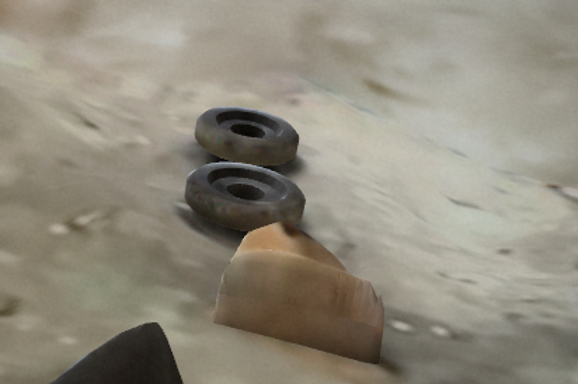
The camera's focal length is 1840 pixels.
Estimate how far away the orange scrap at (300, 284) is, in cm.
38.0
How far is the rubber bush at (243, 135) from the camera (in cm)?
47.8
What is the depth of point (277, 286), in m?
0.38
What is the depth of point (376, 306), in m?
0.38
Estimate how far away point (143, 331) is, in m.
0.31
